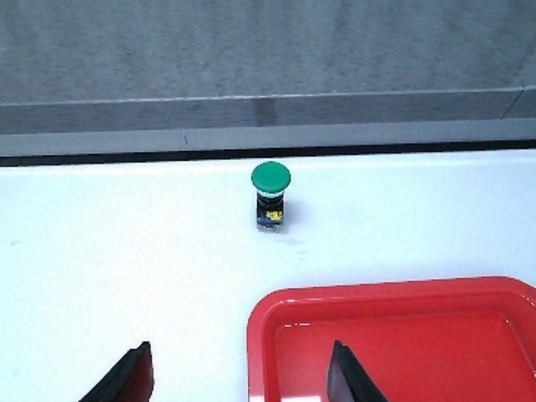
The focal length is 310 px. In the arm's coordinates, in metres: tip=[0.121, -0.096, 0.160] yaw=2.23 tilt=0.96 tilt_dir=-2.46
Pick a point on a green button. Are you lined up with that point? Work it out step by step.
Green button: at (269, 215)
Going straight down, the gripper lands at: (249, 383)
Offset right in the picture: about 0.018 m
Offset up in the picture: about 0.147 m
Picture right, in the arm's axes = (cos(yaw), sin(yaw)) = (cos(2.23), sin(2.23)) = (-0.612, 0.790)
Picture up, in the arm's axes = (-sin(yaw), cos(yaw)) = (-0.790, -0.612)
Move = offset right * picture right + offset up * picture up = 0.018 * (-0.612, 0.790) + 0.147 * (-0.790, -0.612) = (-0.127, -0.076) m
Goal = tip + move = (0.121, -0.096) + (-0.127, -0.076) = (-0.006, -0.172) m
Distance to move = sqrt((-0.127)^2 + (-0.076)^2) = 0.148 m
Lined up (within 0.02 m)? 0.148 >= 0.02, so no
